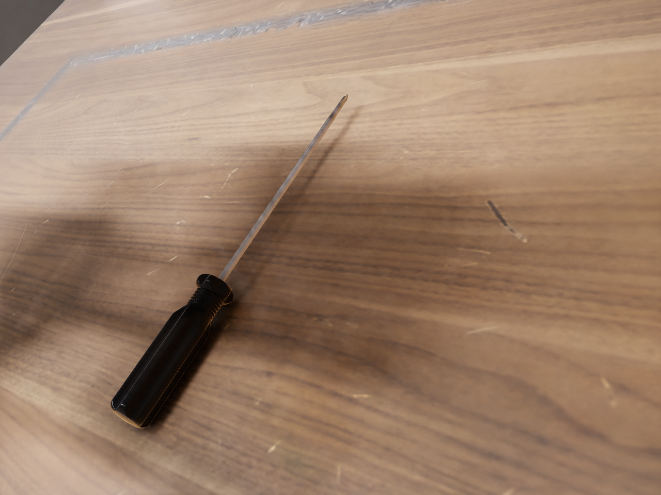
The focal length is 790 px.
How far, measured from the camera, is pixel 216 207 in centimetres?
51.3

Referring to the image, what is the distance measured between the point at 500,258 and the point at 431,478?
0.348 feet

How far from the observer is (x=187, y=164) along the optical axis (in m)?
0.575

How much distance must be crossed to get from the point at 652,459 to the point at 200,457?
0.202 metres

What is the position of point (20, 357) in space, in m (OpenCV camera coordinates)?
(-0.204, 0.072, 0.518)

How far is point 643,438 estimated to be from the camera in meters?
0.264

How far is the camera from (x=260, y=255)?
451 mm

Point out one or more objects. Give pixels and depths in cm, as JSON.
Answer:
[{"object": "black screwdriver", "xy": [139, 392], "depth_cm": 39.4}]

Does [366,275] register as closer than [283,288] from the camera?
Yes

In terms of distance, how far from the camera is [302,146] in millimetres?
507

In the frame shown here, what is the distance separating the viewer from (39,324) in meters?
0.534

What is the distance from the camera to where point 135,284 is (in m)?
0.502

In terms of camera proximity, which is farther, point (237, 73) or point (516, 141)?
point (237, 73)

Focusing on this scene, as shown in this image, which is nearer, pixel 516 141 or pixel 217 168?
pixel 516 141

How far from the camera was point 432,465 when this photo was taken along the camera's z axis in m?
0.300

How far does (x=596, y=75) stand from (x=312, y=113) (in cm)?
19.6

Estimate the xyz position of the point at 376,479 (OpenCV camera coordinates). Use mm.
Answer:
(18, 91, 309)

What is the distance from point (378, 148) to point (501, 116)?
0.076m
